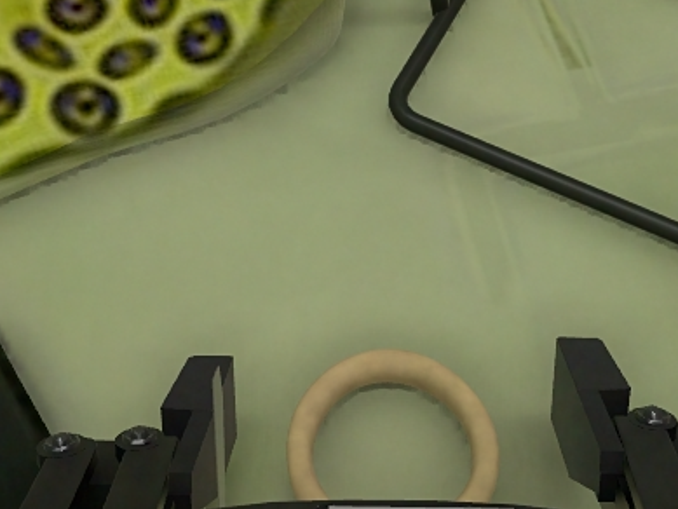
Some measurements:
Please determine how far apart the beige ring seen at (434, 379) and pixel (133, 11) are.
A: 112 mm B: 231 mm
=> A
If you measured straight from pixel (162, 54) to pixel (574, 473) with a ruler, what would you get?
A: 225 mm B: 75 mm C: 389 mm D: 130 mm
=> D
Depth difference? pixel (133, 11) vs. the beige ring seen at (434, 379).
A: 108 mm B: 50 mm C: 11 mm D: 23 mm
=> B
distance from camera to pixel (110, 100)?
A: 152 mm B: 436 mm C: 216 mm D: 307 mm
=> C
